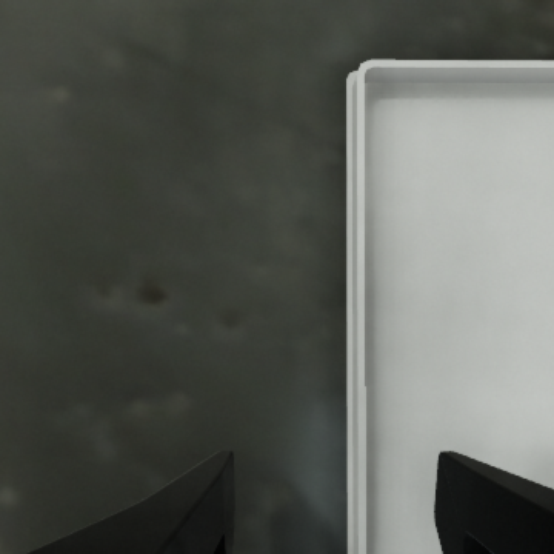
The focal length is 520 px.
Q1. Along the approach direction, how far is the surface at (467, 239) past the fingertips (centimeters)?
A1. 3.4 centimeters from the fingertips.

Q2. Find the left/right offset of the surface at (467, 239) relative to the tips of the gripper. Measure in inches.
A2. 1.3 inches to the right, roughly.

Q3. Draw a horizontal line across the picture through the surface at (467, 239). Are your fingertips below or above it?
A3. The fingertips appear below the surface at (467, 239) in the picture.

